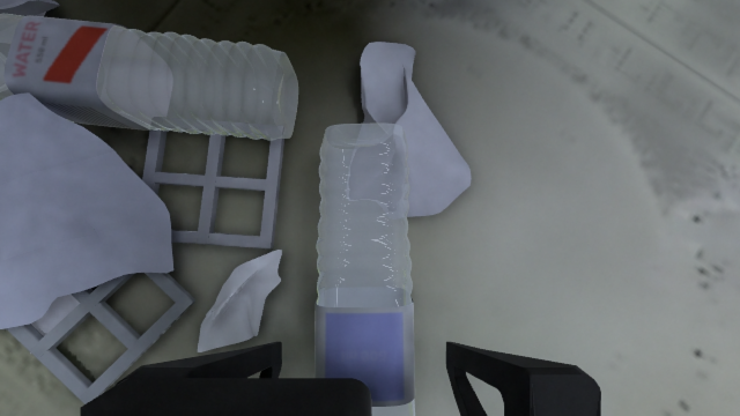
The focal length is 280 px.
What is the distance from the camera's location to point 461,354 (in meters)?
0.12

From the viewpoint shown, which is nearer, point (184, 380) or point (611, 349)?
point (184, 380)

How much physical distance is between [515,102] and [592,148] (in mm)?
64

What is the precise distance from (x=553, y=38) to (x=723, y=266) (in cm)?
19.9

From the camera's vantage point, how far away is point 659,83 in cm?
20.4

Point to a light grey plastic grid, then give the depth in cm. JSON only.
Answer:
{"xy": [132, 340], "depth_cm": 17.6}

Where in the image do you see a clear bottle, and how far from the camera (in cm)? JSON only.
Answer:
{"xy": [349, 318], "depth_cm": 13.5}

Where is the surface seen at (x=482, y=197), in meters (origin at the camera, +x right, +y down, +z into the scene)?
(0.080, -0.008, 0.195)

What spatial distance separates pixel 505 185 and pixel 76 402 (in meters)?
0.32

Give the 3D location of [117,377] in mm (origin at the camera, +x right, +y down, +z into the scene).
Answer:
(-159, 107, 174)

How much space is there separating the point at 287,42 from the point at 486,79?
15.0 centimetres

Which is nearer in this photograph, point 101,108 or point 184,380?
point 184,380

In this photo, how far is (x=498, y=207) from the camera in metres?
0.19

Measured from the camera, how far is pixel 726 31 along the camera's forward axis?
0.682ft

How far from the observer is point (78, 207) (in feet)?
0.56

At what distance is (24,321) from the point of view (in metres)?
0.17

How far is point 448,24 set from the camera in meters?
0.21

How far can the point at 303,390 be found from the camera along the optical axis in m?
0.07
